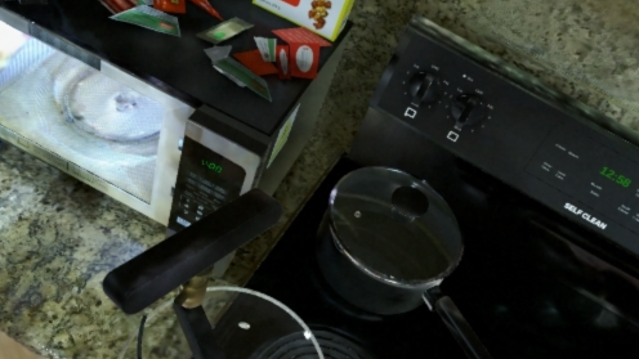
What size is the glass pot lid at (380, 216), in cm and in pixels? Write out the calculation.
Real size ~ 20.2 cm
Opposite edges: (333, 188), (458, 263)
Size in the image = sqrt((458 - 333)**2 + (263 - 188)**2) = 146 px
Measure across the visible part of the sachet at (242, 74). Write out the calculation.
Real size ~ 7.5 cm
Opposite edges: (219, 59), (269, 91)
Size in the image = sqrt((269 - 219)**2 + (91 - 59)**2) = 59 px
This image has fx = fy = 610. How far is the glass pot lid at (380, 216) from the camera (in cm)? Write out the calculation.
Depth = focal length * real size / size in the image = 610 * 20.2 / 146 = 84.4 cm
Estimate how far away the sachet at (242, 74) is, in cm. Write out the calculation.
Depth = focal length * real size / size in the image = 610 * 7.5 / 59 = 77.5 cm
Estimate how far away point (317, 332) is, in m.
0.818
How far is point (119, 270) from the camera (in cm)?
50.2
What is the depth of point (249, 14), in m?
0.871
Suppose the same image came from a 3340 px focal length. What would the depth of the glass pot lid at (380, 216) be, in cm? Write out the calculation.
Depth = focal length * real size / size in the image = 3340 * 20.2 / 146 = 462.1 cm
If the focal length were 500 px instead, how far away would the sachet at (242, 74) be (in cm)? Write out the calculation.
Depth = focal length * real size / size in the image = 500 * 7.5 / 59 = 63.6 cm
